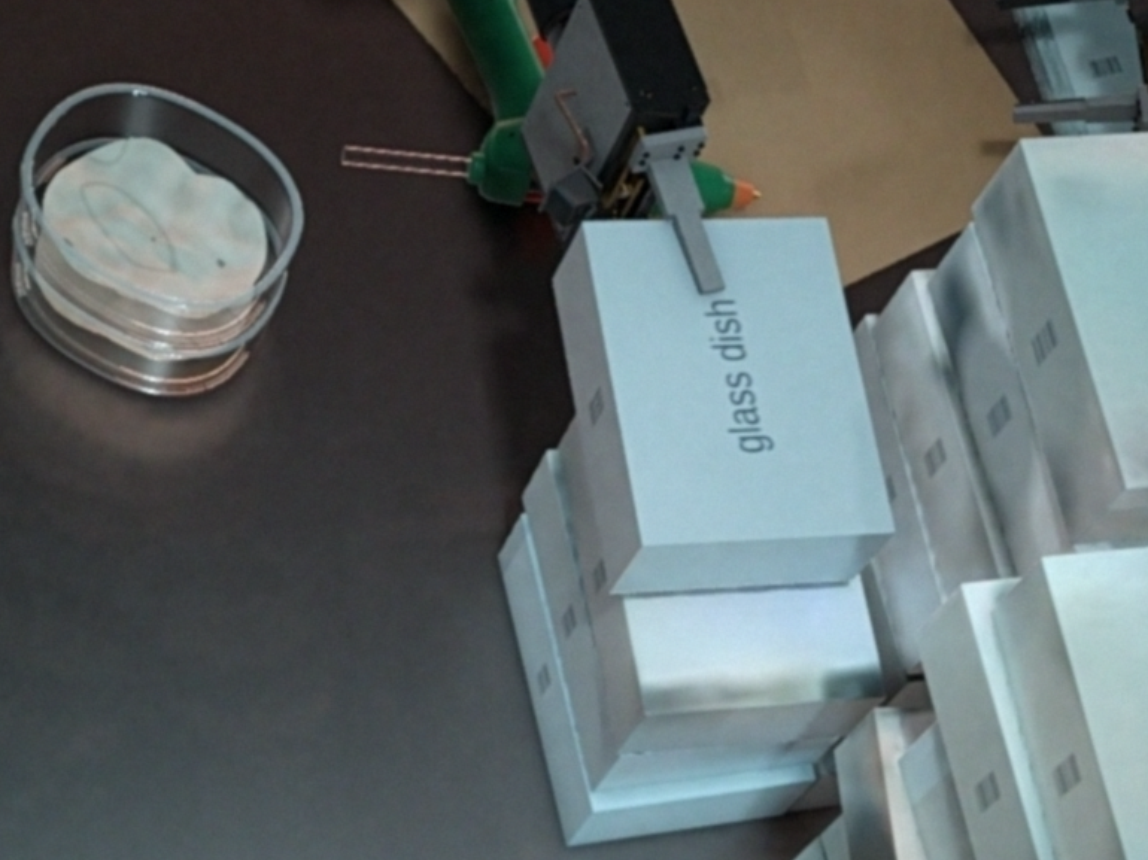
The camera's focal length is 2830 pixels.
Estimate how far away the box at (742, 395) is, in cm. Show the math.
Actual size ~ 15.2 cm
Edges: (578, 425), (860, 375)
Apparent size = sqrt((860 - 578)**2 + (425 - 375)**2) = 286 px
Depth = focal length * actual size / apparent size = 2830 * 15.2 / 286 = 150.4 cm
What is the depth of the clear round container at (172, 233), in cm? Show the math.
Actual size ~ 16.3 cm
Edges: (25, 151), (283, 280)
Apparent size = sqrt((283 - 25)**2 + (280 - 151)**2) = 288 px
Depth = focal length * actual size / apparent size = 2830 * 16.3 / 288 = 160.2 cm
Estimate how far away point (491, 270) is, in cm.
179.7
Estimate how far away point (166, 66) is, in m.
1.797
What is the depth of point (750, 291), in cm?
150.6
